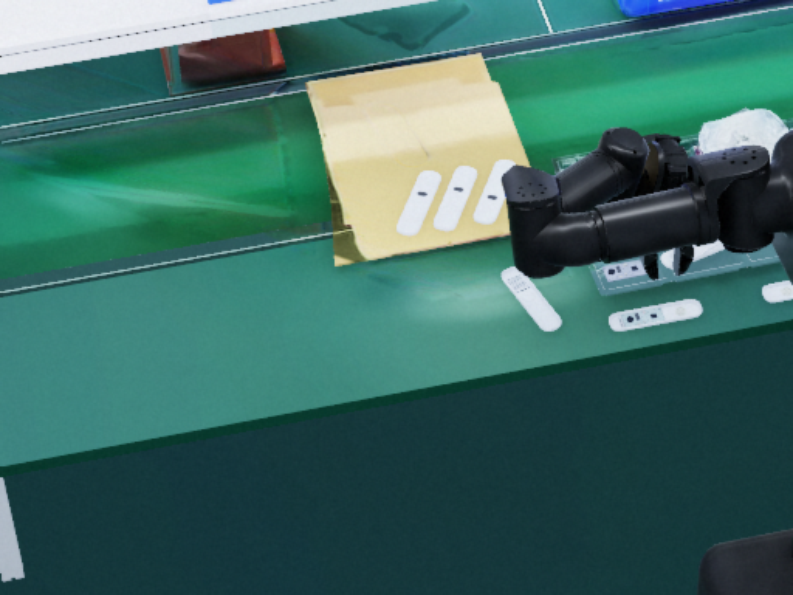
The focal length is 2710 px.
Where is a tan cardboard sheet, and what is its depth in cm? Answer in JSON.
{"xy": [426, 112], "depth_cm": 465.4}
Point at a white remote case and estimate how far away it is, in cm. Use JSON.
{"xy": [691, 309], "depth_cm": 433.9}
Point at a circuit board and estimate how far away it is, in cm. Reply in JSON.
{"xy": [635, 267], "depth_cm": 440.4}
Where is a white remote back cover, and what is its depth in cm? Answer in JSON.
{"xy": [468, 175], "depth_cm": 453.5}
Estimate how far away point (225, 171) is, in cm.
463.3
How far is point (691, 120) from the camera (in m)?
4.679
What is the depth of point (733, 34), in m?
4.827
